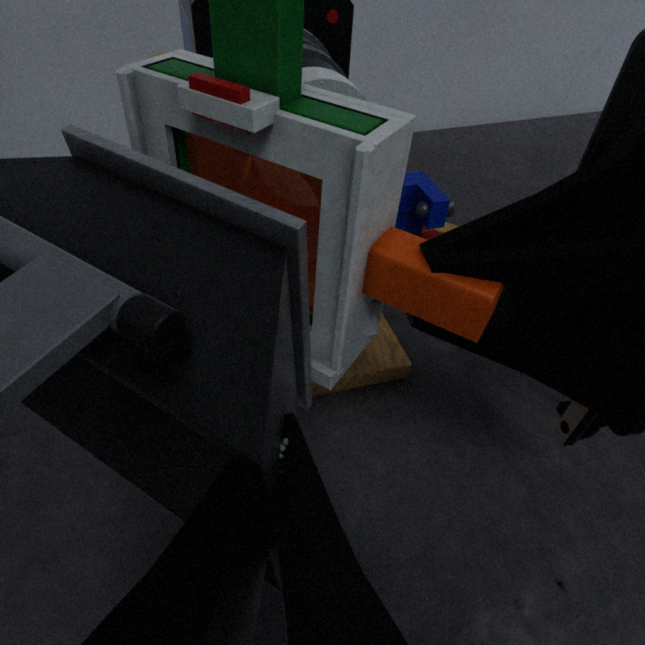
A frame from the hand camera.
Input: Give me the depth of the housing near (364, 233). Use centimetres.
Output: Its depth is about 12.9 cm.
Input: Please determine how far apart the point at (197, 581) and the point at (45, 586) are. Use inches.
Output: Looks like 8.0 in.
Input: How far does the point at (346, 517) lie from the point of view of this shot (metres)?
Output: The point at (346, 517) sits about 0.250 m away.
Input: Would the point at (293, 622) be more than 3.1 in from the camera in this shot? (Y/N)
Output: N
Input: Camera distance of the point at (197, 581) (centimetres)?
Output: About 6.6 cm from the camera.
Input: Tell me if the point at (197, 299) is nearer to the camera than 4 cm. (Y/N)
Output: N
